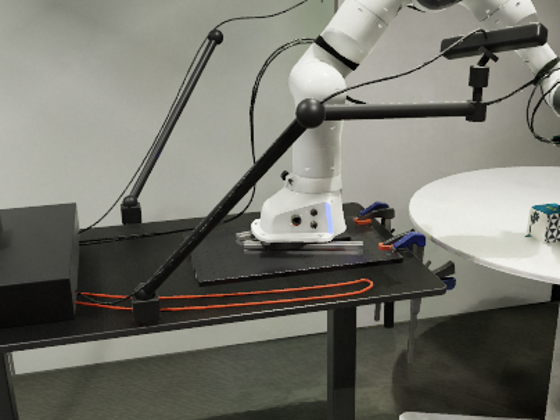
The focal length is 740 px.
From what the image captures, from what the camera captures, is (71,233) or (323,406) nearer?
(71,233)

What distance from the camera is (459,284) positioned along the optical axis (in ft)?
9.978

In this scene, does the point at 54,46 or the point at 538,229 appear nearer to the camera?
the point at 538,229

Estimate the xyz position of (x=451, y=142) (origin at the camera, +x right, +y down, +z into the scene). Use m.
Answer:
(0.654, -0.259, 2.831)

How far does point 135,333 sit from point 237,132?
1.338 meters

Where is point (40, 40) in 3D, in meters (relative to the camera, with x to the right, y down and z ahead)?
(-0.754, -0.533, 2.396)

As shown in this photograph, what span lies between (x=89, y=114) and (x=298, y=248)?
44.33 inches

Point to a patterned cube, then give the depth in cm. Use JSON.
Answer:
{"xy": [552, 226], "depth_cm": 185.6}

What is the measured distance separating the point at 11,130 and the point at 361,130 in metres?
1.201

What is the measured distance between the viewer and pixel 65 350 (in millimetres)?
2738

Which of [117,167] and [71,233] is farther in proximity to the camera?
[117,167]

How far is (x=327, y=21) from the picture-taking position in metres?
2.582

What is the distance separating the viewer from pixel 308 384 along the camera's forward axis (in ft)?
8.594

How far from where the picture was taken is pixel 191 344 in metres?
2.847

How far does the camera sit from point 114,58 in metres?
2.462

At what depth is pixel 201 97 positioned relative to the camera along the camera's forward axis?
8.416ft

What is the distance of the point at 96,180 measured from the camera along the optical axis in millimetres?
2572

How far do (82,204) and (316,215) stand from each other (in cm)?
118.1
